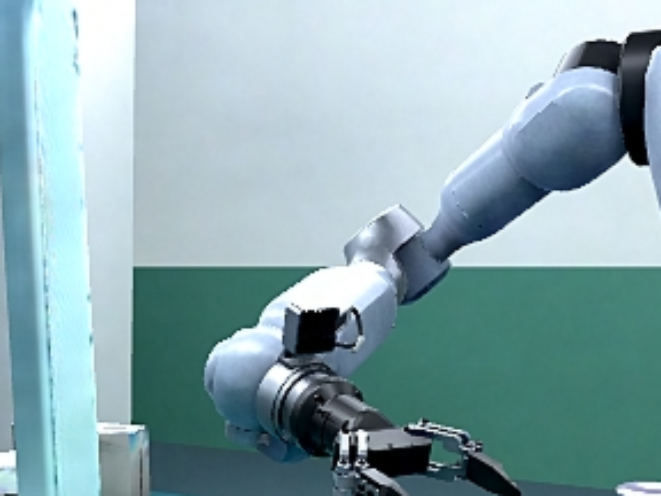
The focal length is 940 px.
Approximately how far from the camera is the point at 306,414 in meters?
0.772

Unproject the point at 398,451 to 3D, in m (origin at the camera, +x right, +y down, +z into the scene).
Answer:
(0.052, 0.154, 0.708)

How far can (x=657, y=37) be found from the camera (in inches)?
33.56

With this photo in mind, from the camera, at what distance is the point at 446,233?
43.79 inches

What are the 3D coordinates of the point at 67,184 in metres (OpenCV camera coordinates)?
(-0.177, -0.043, 0.651)

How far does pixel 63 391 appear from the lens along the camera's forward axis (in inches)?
25.42

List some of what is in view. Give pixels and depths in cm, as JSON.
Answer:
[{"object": "pale blue shelf post", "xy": [47, 104], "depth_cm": 63.6}]

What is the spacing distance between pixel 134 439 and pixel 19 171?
430mm

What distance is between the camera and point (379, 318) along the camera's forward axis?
1000 millimetres

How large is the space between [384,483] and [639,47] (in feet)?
1.577

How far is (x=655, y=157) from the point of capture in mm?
829

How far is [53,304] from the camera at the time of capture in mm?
640

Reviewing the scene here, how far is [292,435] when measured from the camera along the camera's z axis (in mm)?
785
